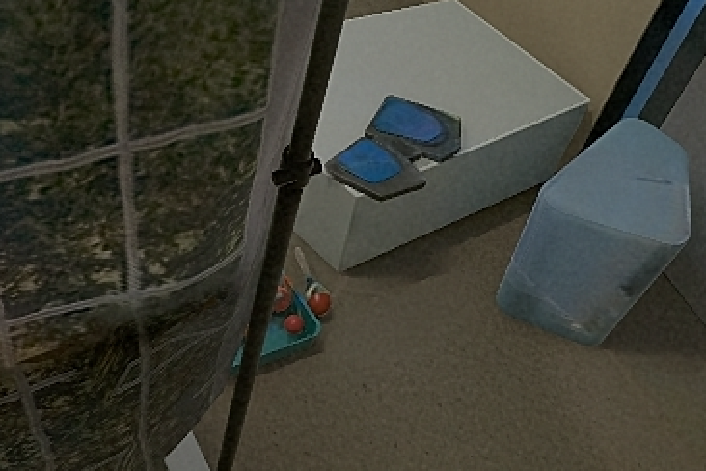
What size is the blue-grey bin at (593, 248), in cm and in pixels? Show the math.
Real span ≈ 48.9 cm
Edge pixels: (523, 321), (676, 143)
Span in pixels = √((676 - 523)² + (321 - 143)²) = 235 px
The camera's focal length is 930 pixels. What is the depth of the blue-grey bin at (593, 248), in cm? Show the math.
Distance = focal length · real span / span in pixels = 930 · 48.9 / 235 = 193.5 cm
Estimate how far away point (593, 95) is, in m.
2.11
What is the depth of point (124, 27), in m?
0.70
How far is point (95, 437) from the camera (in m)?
1.19
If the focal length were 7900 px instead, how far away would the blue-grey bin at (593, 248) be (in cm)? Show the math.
Distance = focal length · real span / span in pixels = 7900 · 48.9 / 235 = 1643.9 cm
